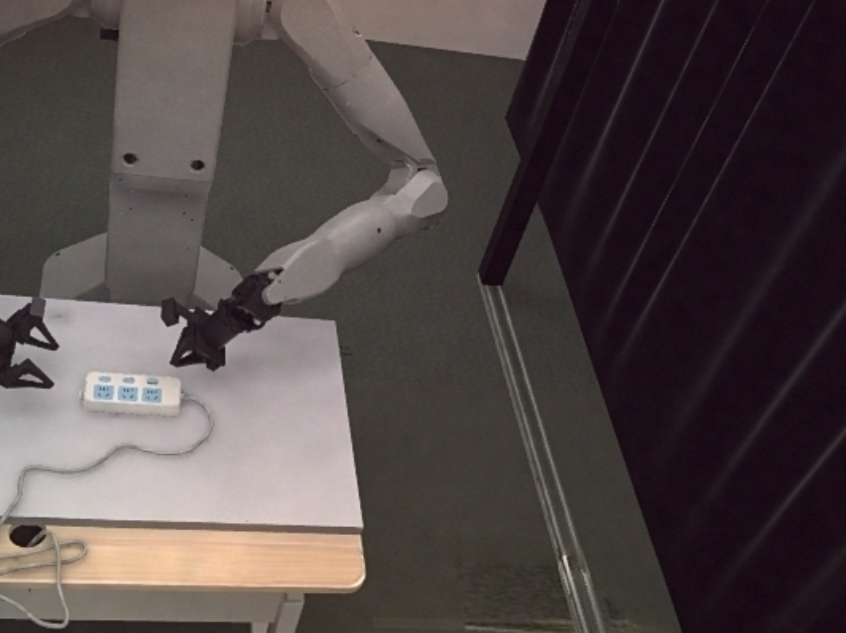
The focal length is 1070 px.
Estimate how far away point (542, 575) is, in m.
2.647
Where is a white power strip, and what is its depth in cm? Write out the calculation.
Pixel: (153, 392)
Opposite edges: (81, 391), (188, 397)
Span in pixels = sqrt((188 - 81)^2 + (397 - 391)^2) = 107 px
Physical span ≈ 18.9 cm
Depth = focal length * physical span / span in pixels = 1070 * 18.9 / 107 = 189.0 cm
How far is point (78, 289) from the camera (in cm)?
246.8
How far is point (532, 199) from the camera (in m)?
3.131
